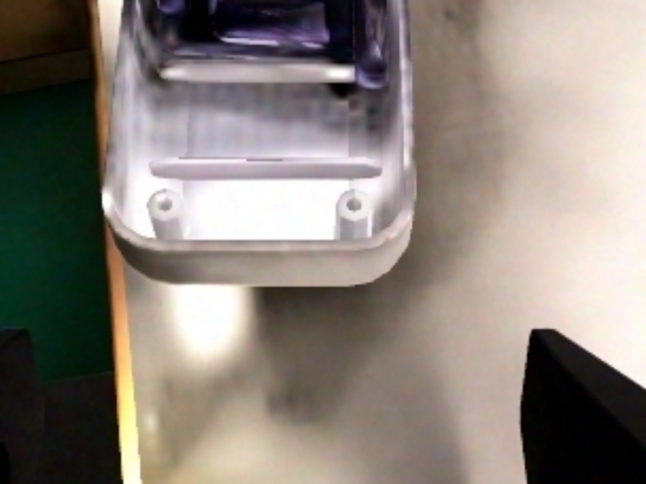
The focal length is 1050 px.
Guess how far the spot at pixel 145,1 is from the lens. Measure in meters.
0.171 meters.
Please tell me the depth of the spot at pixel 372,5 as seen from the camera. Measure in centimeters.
16.9 centimeters.
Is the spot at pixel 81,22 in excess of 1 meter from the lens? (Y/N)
N.
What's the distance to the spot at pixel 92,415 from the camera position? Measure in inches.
26.8 inches.
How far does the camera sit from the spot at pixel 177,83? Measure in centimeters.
17.0 centimeters.
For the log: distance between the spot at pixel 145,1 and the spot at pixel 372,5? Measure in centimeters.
3.6 centimeters.
